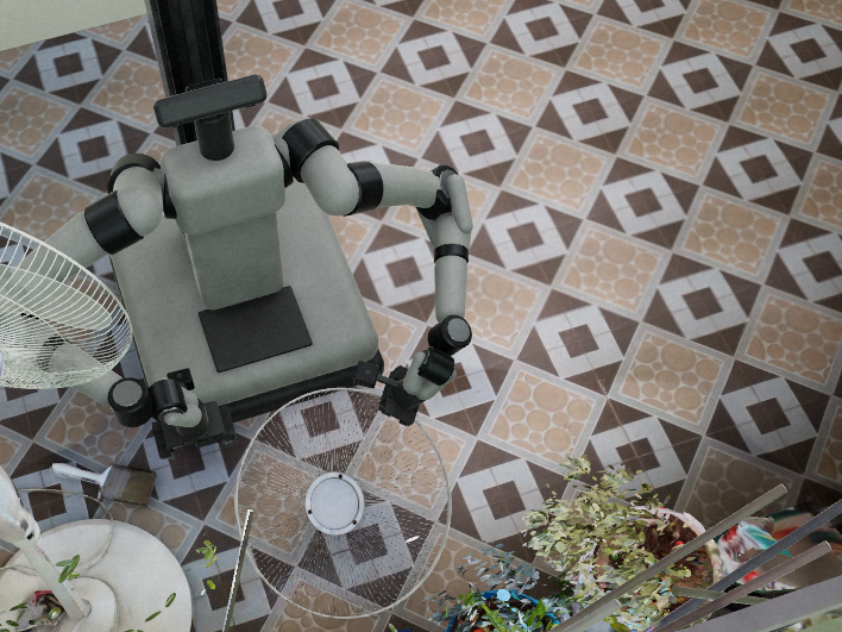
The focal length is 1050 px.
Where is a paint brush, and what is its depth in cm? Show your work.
Location: (140, 481)
Endpoints: (54, 471), (151, 489)
Span in pixels = √((151 − 54)² + (489 − 471)²) = 99 px
True span ≈ 21.4 cm
Depth = focal length × true span ÷ span in pixels = 1050 × 21.4 ÷ 99 = 227.0 cm
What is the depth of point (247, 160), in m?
1.758
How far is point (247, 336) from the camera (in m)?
2.103
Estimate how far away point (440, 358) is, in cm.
188.0
